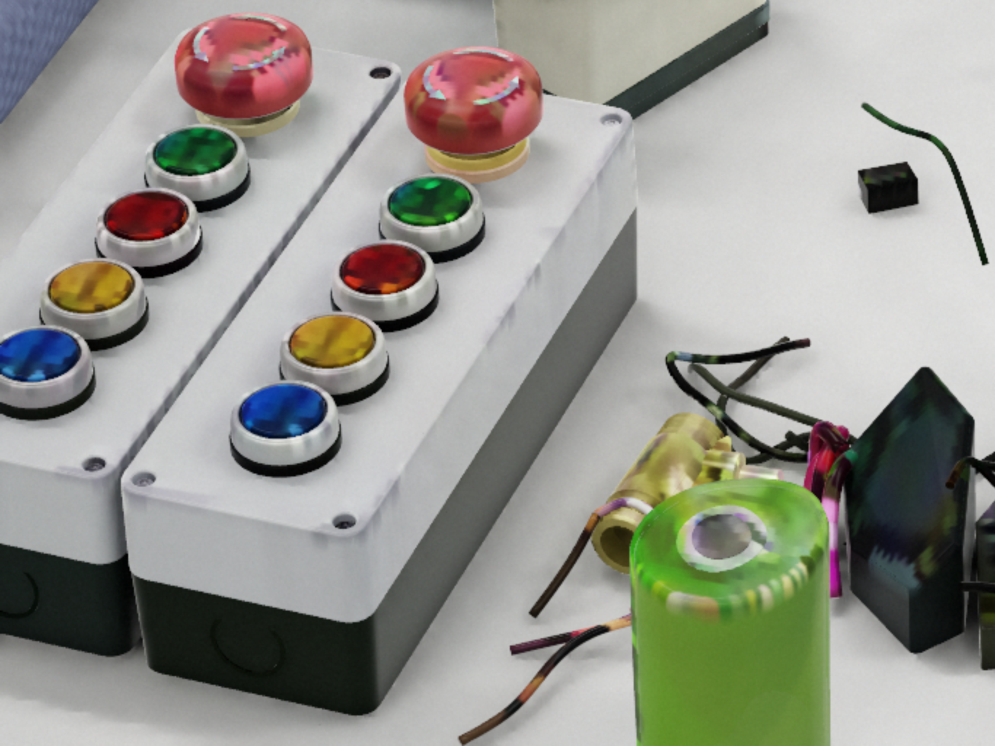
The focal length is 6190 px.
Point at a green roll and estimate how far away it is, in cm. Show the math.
Location: (761, 672)
Opposite edges: (631, 611), (830, 611)
Size in the image = 830 - 631 = 199 px
Physical size ≈ 5.2 cm
Distance = focal length * physical size / size in the image = 6190 * 5.2 / 199 = 161.7 cm
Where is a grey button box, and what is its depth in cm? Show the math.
Location: (487, 295)
Opposite edges: (247, 301), (524, 476)
Size in the image = sqrt((524 - 247)^2 + (476 - 301)^2) = 328 px
Physical size ≈ 9.5 cm
Distance = focal length * physical size / size in the image = 6190 * 9.5 / 328 = 179.3 cm
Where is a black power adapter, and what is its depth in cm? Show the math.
Location: (928, 432)
Opposite edges: (874, 614), (962, 406)
Size in the image = sqrt((962 - 874)^2 + (614 - 406)^2) = 226 px
Physical size ≈ 6.2 cm
Distance = focal length * physical size / size in the image = 6190 * 6.2 / 226 = 169.8 cm
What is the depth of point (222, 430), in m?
1.66
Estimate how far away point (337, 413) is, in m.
1.66
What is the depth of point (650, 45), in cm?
188.5
